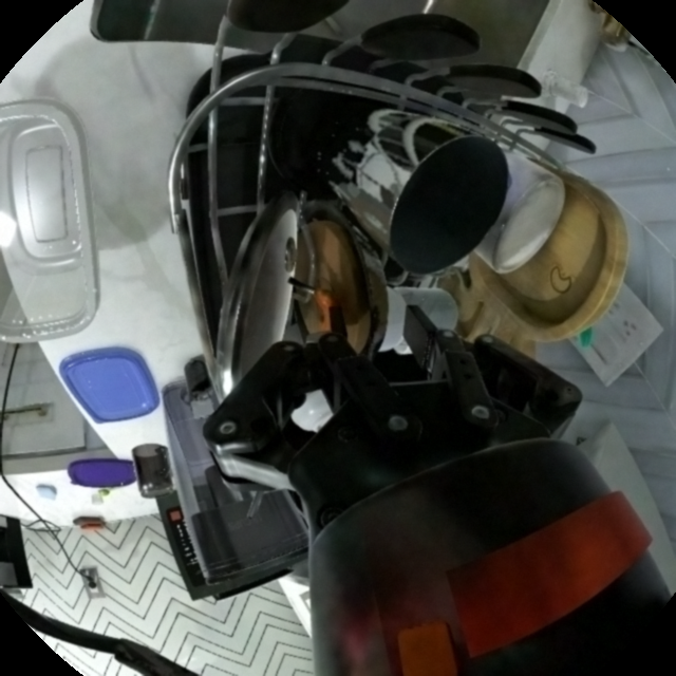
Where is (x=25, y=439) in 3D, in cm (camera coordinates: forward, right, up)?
(35.4, -70.6, -23.1)

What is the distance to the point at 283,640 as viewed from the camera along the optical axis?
2.132 ft

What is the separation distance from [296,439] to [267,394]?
21.7cm

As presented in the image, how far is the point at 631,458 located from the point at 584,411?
11.3 cm

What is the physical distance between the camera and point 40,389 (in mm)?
442

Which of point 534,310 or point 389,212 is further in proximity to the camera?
point 534,310

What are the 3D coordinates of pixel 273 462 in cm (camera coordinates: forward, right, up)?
(7.4, -1.8, -3.4)

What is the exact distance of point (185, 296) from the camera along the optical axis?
26.2cm

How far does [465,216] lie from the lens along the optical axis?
13.4cm

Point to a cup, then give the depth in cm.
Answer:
(424,201), 15.0 cm

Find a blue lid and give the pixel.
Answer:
[107, 373]

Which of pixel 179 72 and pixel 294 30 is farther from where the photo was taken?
pixel 179 72

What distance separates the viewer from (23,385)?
16.50 inches

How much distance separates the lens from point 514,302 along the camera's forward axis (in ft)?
0.748

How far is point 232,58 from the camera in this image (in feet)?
0.376

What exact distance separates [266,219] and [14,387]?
33.83 inches

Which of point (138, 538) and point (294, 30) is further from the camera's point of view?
point (138, 538)

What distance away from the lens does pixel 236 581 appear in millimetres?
518

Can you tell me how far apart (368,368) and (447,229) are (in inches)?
3.69
